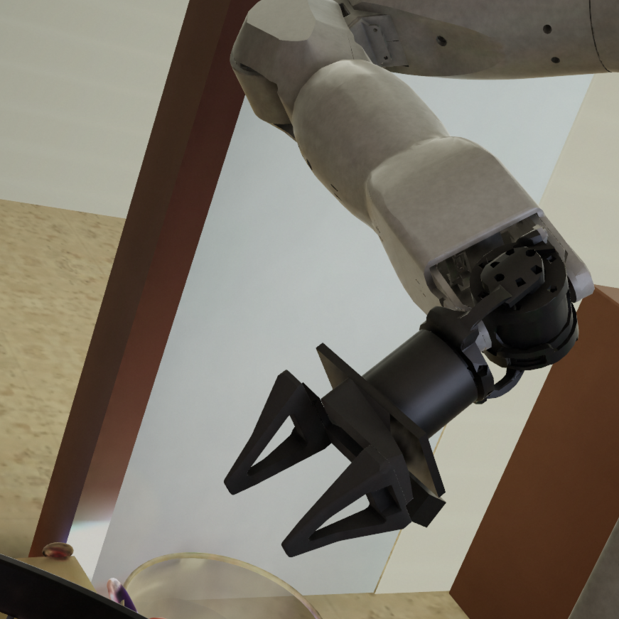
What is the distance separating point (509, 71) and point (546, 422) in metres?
1.544

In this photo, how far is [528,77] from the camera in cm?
100.9

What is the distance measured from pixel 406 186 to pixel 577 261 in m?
0.135

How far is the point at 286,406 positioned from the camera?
71.6 cm

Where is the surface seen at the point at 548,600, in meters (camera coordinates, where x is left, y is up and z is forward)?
(-0.494, -0.600, 2.380)

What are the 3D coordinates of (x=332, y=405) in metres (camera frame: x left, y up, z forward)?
(-0.014, -0.058, 0.703)

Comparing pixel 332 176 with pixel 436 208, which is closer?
pixel 436 208

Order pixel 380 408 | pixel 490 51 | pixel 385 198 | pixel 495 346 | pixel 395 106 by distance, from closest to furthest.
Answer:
pixel 380 408 → pixel 495 346 → pixel 385 198 → pixel 395 106 → pixel 490 51

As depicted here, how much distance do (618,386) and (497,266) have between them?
5.362ft

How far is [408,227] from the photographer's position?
2.579 ft

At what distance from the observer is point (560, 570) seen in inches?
93.00

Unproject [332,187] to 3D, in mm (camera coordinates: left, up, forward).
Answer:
(-18, 96, 922)

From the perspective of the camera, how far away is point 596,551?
2284 mm

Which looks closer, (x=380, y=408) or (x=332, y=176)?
(x=380, y=408)

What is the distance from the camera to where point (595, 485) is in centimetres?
230.6

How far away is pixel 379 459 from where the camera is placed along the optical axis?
668 millimetres

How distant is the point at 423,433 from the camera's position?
2.201 ft

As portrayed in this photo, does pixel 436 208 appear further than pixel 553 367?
No

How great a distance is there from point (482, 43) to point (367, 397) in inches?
16.46

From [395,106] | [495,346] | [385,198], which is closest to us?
[495,346]

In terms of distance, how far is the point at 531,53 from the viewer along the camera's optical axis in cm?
97.0

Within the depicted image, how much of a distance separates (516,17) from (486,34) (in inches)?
1.20
